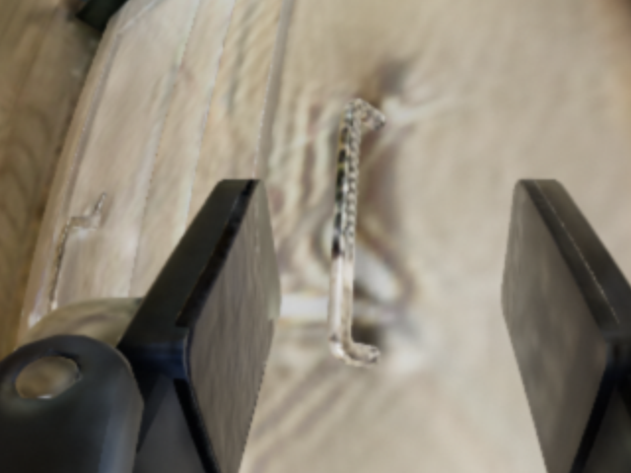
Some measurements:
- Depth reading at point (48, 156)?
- ~0.650m
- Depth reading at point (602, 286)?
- ~0.045m
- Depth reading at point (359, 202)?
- ~0.216m
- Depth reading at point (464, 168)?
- ~0.184m
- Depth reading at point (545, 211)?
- ~0.058m
